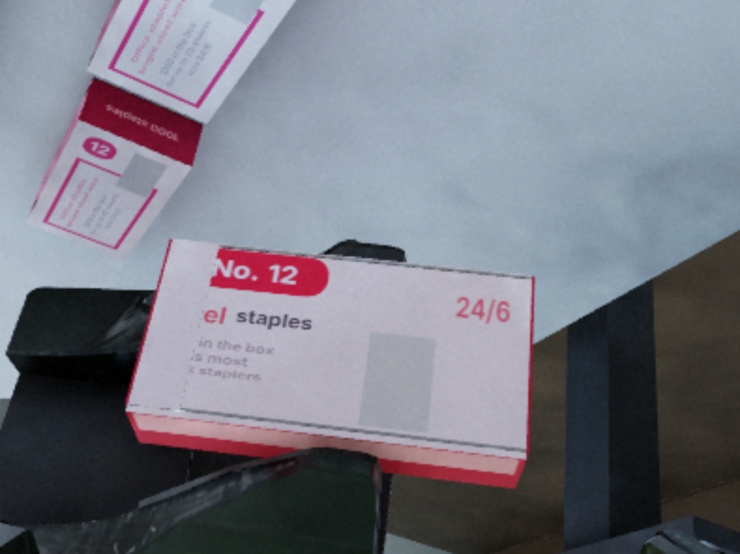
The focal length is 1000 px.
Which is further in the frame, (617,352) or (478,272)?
(617,352)

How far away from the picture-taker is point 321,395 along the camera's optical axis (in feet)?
0.555

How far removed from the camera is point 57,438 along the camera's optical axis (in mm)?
252

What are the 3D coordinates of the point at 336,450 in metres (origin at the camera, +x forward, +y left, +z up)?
(0.168, 0.006, -0.029)

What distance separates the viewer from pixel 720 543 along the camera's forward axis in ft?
1.757

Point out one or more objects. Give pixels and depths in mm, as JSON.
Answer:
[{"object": "staple box", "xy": [321, 362], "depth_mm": 173}]

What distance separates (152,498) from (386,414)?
62mm

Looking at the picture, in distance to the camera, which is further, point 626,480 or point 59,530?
point 626,480

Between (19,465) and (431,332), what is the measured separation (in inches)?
5.02

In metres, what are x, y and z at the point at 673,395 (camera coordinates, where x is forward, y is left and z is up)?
(1.727, -0.514, -0.202)

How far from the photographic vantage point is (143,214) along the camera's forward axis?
1.053ft

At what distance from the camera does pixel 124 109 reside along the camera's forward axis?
0.292 meters

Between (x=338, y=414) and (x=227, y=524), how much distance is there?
3.6 centimetres

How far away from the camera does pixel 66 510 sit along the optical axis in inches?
9.52

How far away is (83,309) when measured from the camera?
0.832 ft

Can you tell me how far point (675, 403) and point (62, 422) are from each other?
1622 millimetres

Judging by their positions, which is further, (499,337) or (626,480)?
(626,480)

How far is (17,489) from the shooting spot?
24.4cm
